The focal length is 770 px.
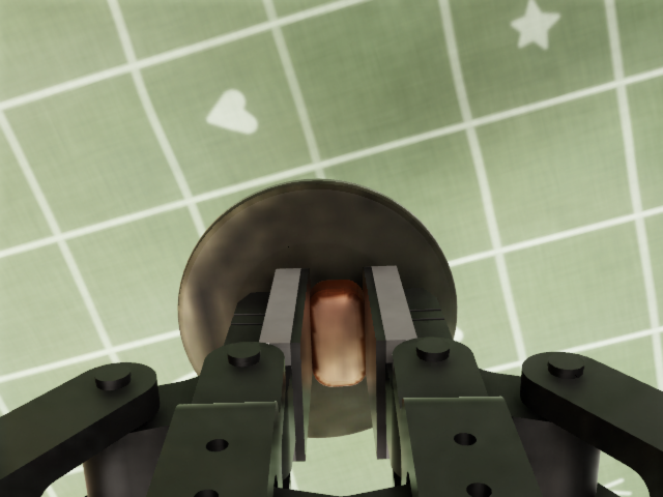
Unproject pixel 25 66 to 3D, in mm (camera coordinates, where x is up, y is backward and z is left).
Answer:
(57, -240, 96)

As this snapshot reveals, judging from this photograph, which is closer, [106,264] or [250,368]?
[250,368]

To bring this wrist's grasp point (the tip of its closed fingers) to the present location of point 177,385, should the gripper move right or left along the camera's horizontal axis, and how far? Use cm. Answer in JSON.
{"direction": "left", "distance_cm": 2.5}

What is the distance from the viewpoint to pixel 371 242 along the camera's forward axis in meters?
0.155

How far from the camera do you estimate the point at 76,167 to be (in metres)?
0.254

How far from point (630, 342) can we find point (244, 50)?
0.173 m

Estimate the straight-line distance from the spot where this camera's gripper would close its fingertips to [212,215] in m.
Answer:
0.119

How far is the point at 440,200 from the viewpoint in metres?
0.259

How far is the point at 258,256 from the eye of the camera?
0.155m

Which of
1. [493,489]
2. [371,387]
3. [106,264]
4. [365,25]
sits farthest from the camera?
[106,264]

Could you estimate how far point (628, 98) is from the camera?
0.245 metres

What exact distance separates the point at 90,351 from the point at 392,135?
0.447 feet

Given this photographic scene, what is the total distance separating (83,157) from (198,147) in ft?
0.126

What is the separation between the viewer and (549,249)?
0.266 m

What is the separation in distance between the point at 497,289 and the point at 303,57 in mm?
106

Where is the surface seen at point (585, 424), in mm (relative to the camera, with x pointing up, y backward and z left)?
(-23, -99, -33)

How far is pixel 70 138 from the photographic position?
0.250 m

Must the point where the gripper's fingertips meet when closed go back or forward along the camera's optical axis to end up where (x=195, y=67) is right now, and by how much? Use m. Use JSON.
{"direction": "forward", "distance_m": 0.088}

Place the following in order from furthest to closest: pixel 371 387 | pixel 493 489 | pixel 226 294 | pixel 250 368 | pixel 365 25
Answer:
pixel 365 25, pixel 226 294, pixel 371 387, pixel 250 368, pixel 493 489

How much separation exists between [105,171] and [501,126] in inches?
5.17

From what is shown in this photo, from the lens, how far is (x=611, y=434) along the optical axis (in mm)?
95

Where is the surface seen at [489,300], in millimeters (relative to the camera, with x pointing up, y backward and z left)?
(-19, -275, -57)

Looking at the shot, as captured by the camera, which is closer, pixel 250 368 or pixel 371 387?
pixel 250 368

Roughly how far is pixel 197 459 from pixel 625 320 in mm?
231

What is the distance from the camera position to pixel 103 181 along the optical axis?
0.256m

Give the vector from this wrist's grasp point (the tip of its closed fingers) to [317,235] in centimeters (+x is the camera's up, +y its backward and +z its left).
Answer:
(1.8, -0.1, 0.4)
